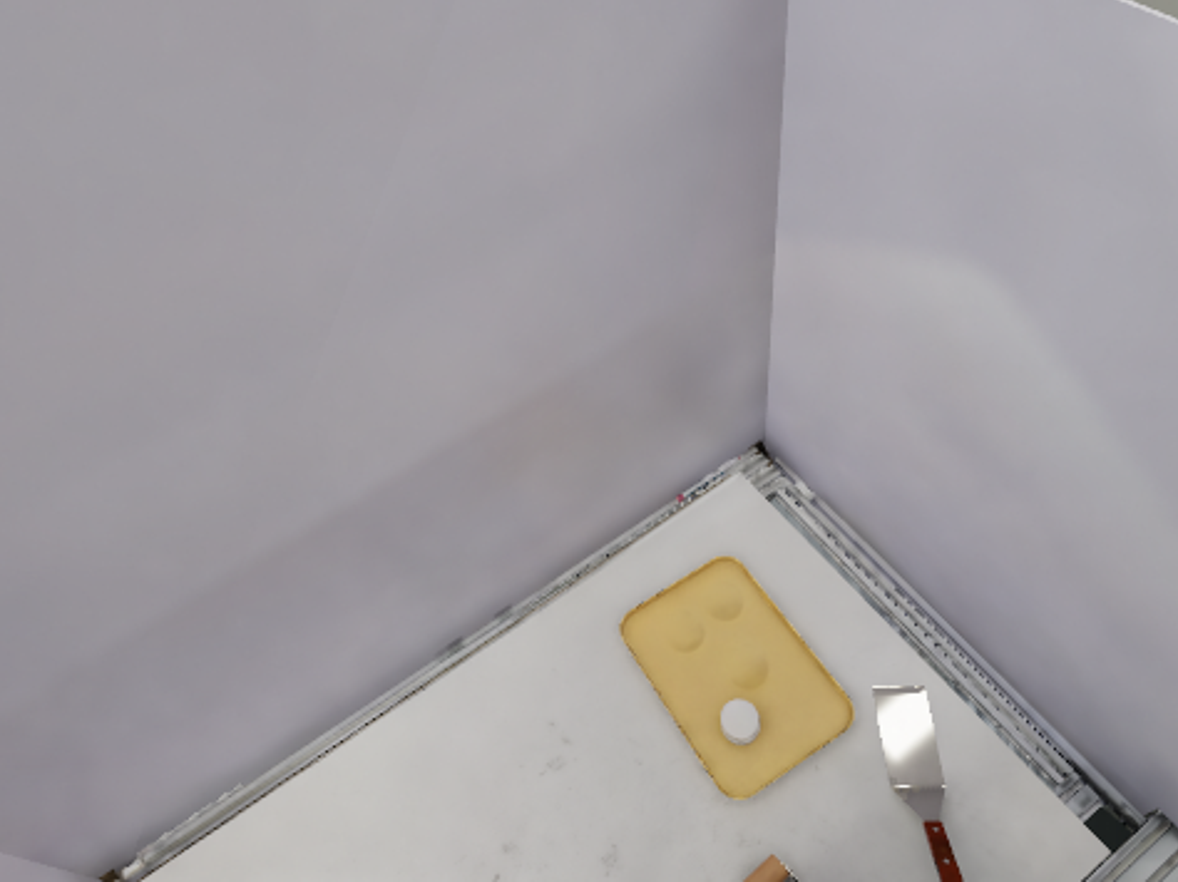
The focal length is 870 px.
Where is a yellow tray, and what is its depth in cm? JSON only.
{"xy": [709, 619], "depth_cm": 133.4}
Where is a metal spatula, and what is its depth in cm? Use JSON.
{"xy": [913, 756], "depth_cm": 118.3}
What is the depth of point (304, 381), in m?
0.864
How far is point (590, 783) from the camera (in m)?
1.217
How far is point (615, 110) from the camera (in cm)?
86.7
